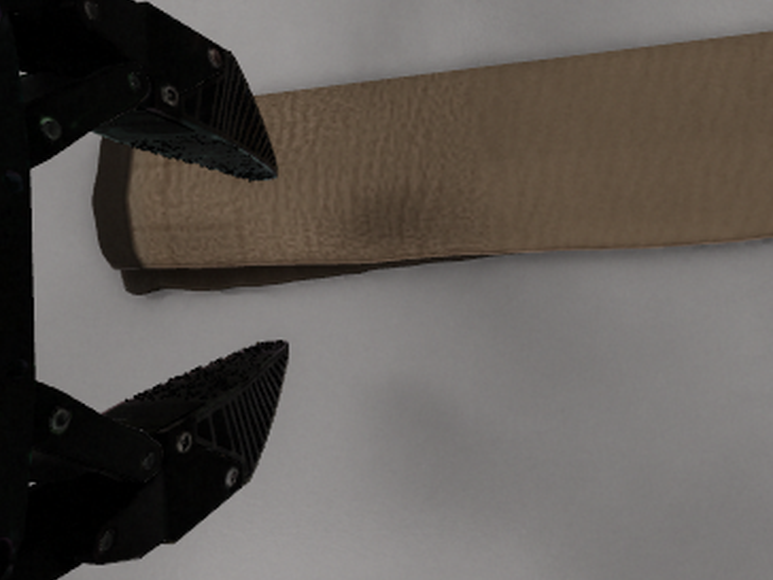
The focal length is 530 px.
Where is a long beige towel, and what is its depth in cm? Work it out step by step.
Pixel: (538, 173)
Endpoints: (606, 51), (631, 248)
Span in pixels = √((631 − 606)² + (248 − 51)²) = 199 px
Actual span ≈ 8.4 cm
Distance from the camera = focal length × actual span ÷ span in pixels = 530 × 8.4 ÷ 199 = 22.4 cm
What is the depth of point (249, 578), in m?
0.244
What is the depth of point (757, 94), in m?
0.208
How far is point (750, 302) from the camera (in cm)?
21.6
